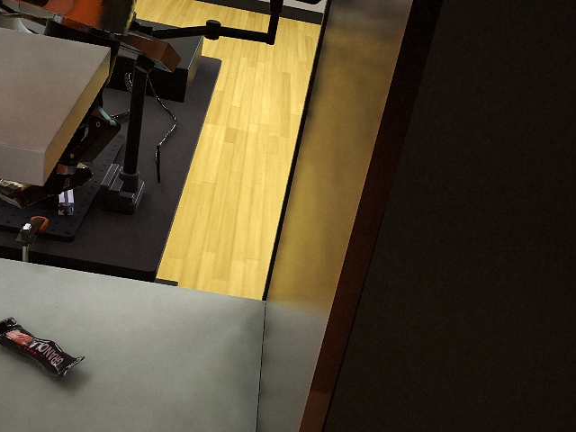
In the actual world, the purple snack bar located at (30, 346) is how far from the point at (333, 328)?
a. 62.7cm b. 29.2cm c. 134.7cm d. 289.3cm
a.
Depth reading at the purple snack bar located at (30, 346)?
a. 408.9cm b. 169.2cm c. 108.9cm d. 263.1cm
c.
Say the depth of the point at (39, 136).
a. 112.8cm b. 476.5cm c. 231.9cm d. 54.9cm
d.
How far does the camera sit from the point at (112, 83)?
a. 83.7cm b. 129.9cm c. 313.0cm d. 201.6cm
d.
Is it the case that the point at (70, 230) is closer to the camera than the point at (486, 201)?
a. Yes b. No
b.
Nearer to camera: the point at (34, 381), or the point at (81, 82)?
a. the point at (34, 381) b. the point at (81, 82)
b.
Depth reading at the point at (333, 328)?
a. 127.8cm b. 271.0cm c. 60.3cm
c.
